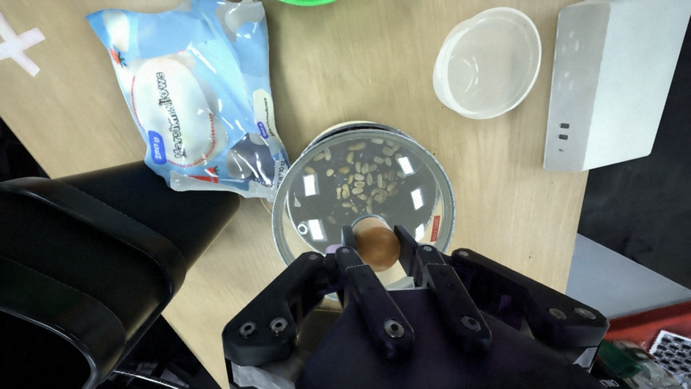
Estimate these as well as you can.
Operator: Can you measure the blue marshmallow bag at (168, 91) to the translucent plastic cup at (493, 53)?
Options: 63 cm | 9 cm | 33 cm | 17 cm
Robot: 33 cm
Operator: At what distance from the camera does the spot at (116, 33) appear?
Options: 19 cm | 10 cm
Robot: 19 cm
Operator: What distance separates the spot at (375, 130) from the black stacked bins at (176, 223)?
Options: 18 cm | 87 cm | 8 cm | 40 cm
Robot: 18 cm
Operator: Distance between the white rectangular box at (615, 42) and the spot at (197, 140) please
Options: 23 cm | 13 cm | 40 cm
Robot: 40 cm
Operator: Please determine whether the black stacked bins at (176, 223) is closer to the camera than the translucent plastic cup at (493, 53).
Options: No | Yes
Robot: Yes
